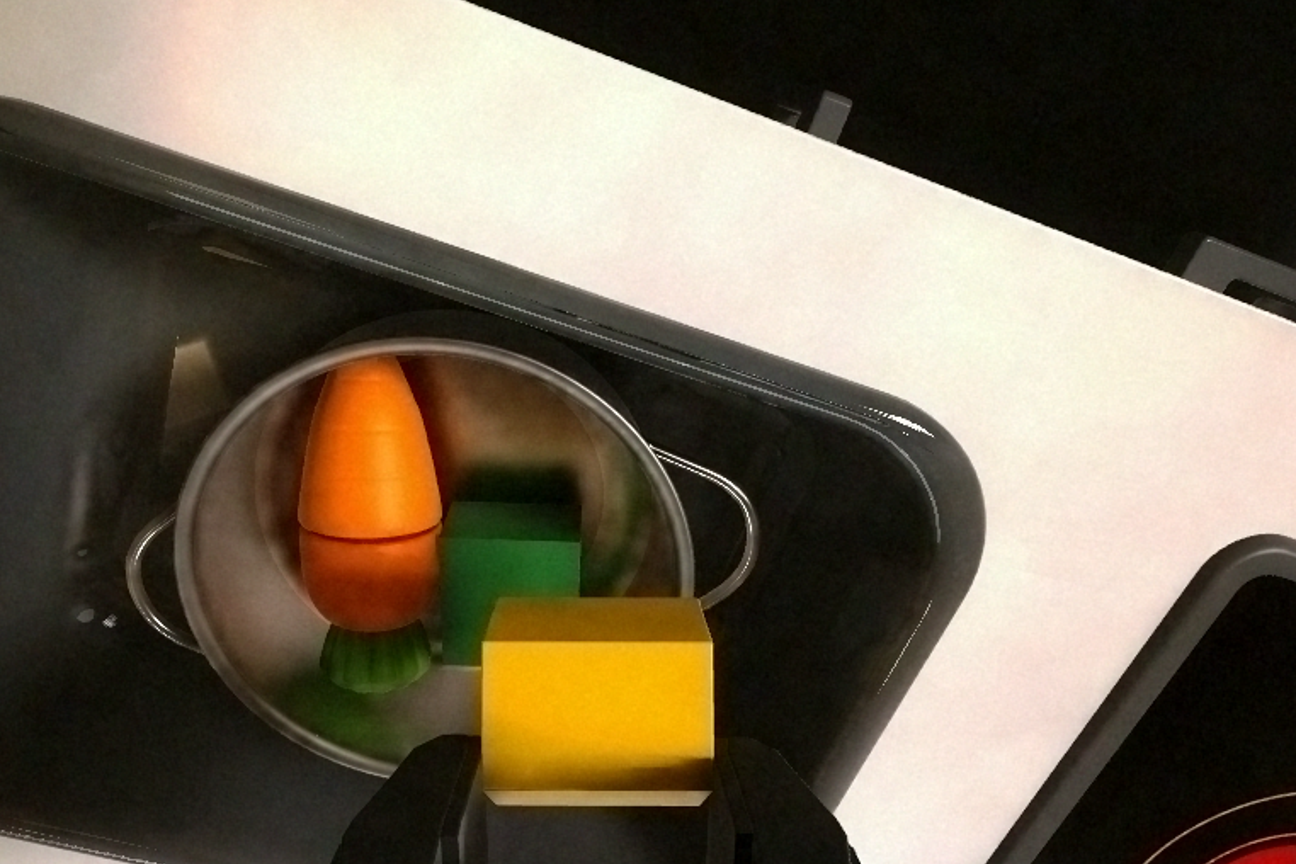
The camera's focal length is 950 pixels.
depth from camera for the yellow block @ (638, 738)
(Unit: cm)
16.2 centimeters
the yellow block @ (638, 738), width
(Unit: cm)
3.9 centimeters
